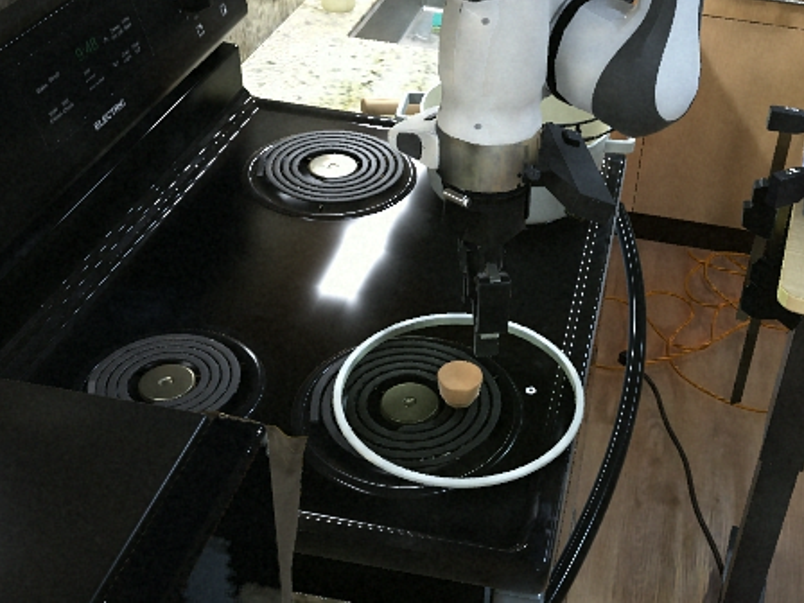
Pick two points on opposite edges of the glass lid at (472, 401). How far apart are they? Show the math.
True size ≈ 24.3 cm
Edges: (334, 401), (582, 401)
Size in pixels = 582 - 334 = 248 px
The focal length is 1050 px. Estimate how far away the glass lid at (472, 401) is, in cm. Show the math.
Distance = focal length × true size / size in pixels = 1050 × 24.3 / 248 = 102.9 cm
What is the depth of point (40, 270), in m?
1.081
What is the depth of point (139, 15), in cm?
120.9
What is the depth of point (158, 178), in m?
1.312
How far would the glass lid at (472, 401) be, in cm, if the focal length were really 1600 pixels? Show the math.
Distance = focal length × true size / size in pixels = 1600 × 24.3 / 248 = 156.8 cm
